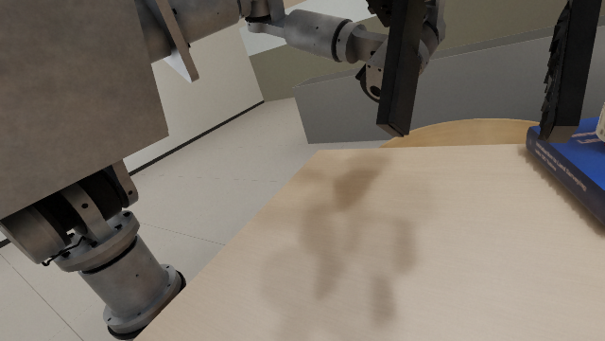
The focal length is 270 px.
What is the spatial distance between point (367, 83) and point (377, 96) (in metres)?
0.024

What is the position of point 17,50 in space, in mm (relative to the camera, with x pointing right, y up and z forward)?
(-277, 116, 259)

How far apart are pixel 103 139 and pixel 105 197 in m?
0.114

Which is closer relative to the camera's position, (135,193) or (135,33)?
(135,33)

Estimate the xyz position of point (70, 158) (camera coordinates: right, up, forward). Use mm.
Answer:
(-288, 15, 331)

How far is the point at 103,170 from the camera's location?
0.432 metres

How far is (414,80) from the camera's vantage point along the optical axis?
0.158 m

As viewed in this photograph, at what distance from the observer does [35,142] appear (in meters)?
0.295

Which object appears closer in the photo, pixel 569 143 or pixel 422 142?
pixel 569 143

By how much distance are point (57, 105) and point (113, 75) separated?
73 mm

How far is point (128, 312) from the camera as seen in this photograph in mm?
469

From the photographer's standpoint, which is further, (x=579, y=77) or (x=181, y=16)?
(x=181, y=16)

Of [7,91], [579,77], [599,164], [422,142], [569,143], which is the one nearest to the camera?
[579,77]

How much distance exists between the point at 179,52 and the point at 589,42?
451 millimetres

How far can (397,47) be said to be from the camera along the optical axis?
0.144 meters

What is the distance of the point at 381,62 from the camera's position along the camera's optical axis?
0.334m

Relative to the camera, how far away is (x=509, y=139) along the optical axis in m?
0.675

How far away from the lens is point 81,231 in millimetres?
434

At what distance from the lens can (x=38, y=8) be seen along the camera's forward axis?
261 millimetres

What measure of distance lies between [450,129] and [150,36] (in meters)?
0.735

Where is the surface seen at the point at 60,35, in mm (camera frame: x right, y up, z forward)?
(-257, 143, 283)

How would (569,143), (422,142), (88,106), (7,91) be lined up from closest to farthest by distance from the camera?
1. (7,91)
2. (88,106)
3. (569,143)
4. (422,142)

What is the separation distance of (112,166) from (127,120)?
90 mm
